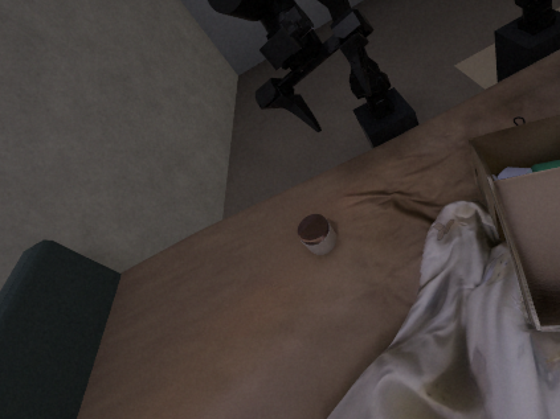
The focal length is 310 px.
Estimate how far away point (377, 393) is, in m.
0.379
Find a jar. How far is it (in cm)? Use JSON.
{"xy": [326, 249], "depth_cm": 64.9}
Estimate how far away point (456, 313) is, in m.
0.425
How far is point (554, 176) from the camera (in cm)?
39.8
